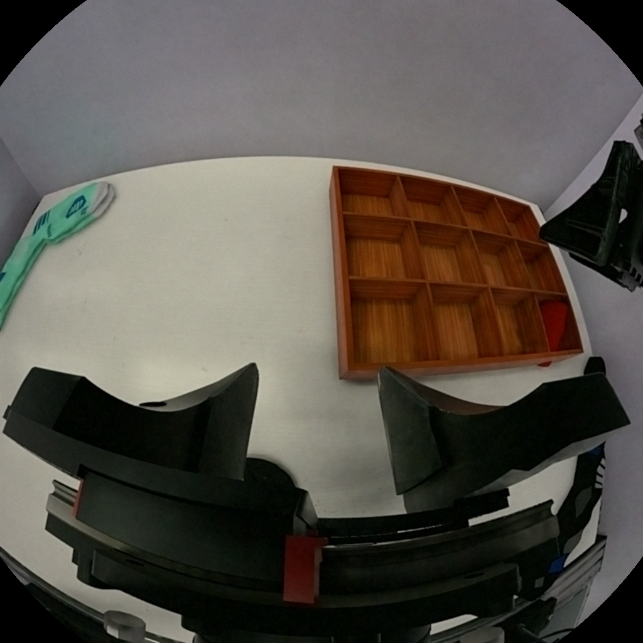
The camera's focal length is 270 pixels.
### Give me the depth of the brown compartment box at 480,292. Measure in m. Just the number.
0.283

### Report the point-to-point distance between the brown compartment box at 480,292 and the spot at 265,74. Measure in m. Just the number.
0.399

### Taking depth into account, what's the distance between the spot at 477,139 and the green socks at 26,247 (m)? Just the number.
0.824

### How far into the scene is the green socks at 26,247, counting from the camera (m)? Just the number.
0.277

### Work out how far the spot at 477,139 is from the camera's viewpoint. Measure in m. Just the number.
0.339

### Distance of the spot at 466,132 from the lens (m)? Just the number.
0.331

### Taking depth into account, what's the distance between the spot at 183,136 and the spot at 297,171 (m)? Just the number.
0.207

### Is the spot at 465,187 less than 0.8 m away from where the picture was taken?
yes

